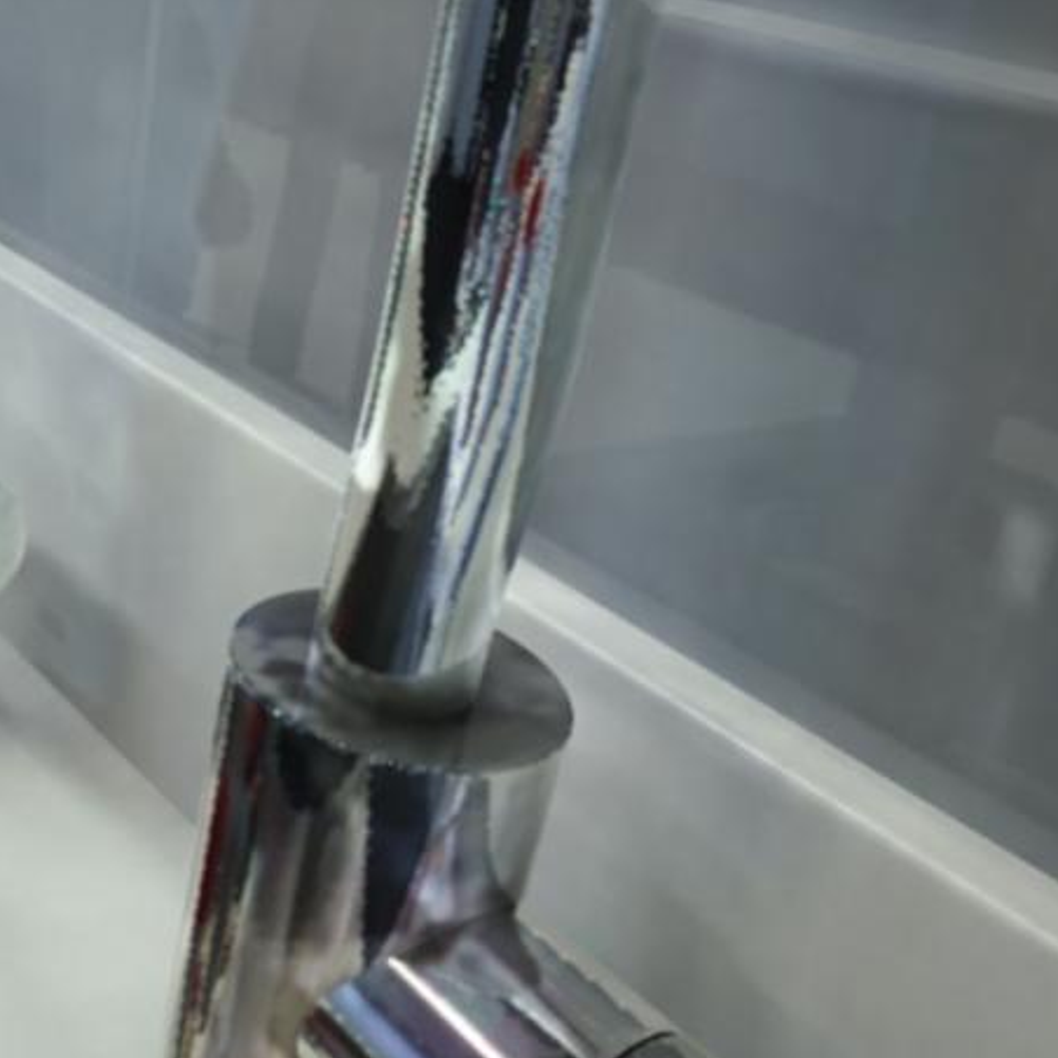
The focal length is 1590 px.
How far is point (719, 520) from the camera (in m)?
0.26
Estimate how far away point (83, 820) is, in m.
0.38
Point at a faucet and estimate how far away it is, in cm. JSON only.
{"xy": [485, 347], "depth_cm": 20.3}
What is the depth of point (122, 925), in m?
0.35
